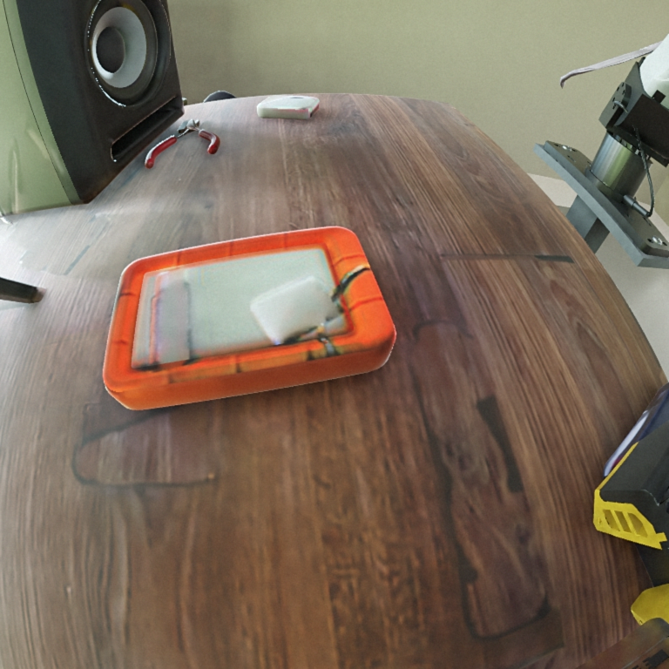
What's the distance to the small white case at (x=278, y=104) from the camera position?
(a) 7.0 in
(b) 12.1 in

b

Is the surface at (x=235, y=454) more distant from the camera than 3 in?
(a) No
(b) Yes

b

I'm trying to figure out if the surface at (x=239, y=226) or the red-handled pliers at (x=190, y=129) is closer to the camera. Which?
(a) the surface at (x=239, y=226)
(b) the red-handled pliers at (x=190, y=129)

a

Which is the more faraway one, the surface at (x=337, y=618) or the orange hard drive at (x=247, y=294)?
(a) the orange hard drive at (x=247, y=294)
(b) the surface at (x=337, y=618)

a

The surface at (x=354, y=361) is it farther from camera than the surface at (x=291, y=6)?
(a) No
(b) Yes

a

